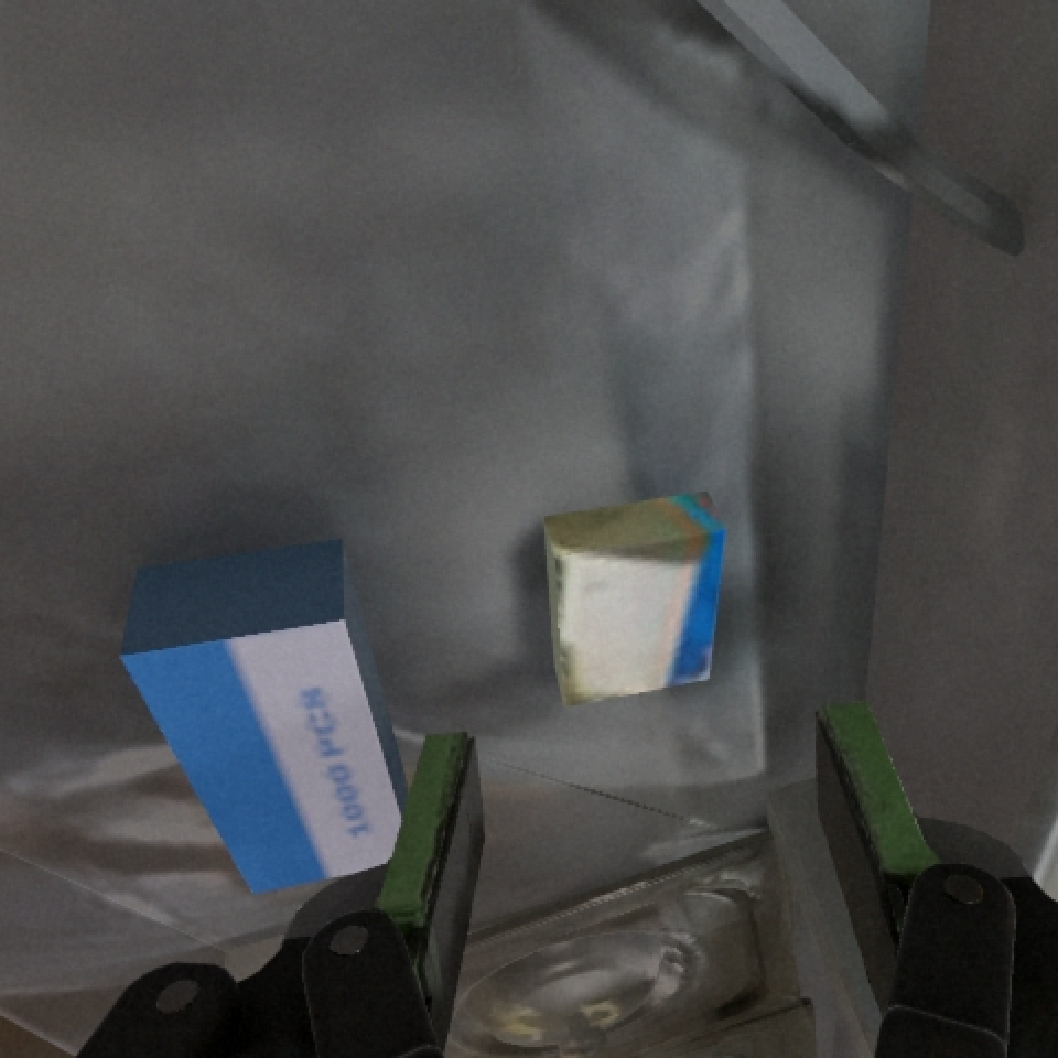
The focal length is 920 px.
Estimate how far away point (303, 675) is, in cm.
17.0
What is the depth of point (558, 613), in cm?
19.0
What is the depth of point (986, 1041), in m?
0.088
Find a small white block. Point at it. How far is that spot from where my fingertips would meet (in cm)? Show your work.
Where the fingertips would meet: at (647, 758), depth: about 15.9 cm
Small white block: at (616, 633), depth: about 19.7 cm
Forward = object depth - fingertip depth = 19.7 - 15.9 = 3.8 cm
Right of the fingertips: about -0.6 cm
Down from the fingertips: about -1.7 cm
Total distance = sqrt(forward^2 + right^2 + down^2) = sqrt(3.8^2 + (-0.6)^2 + (-1.7)^2) = 4.2 cm
